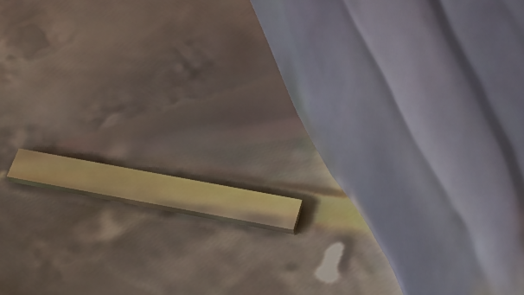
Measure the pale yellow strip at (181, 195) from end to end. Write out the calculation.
Physical size ≈ 18.3 cm
Edges: (12, 165), (299, 217)
Size in pixels = √((299 − 12)² + (217 − 165)²) = 292 px
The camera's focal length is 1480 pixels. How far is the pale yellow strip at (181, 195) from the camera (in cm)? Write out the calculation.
Depth = focal length × physical size ÷ size in pixels = 1480 × 18.3 ÷ 292 = 92.8 cm
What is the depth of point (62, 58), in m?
0.974
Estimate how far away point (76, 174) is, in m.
0.913
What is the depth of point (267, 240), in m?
0.886
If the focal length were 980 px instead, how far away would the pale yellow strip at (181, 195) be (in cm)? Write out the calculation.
Depth = focal length × physical size ÷ size in pixels = 980 × 18.3 ÷ 292 = 61.4 cm
